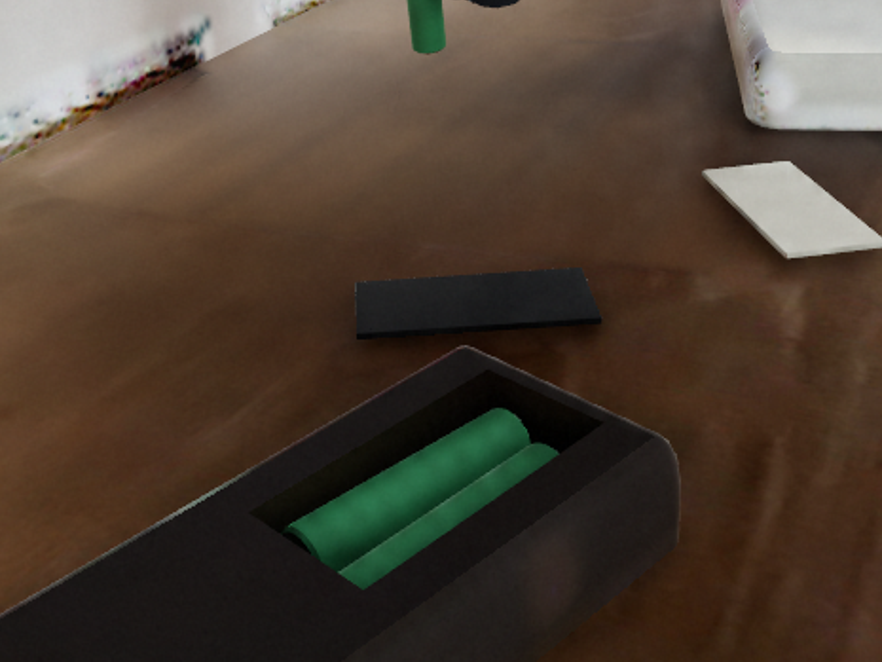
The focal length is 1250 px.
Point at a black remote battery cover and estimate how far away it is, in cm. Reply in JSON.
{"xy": [573, 308], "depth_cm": 26.0}
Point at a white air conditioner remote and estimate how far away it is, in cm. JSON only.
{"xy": [822, 27], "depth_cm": 36.5}
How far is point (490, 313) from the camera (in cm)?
25.9
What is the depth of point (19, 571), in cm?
19.7
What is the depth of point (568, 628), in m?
0.177
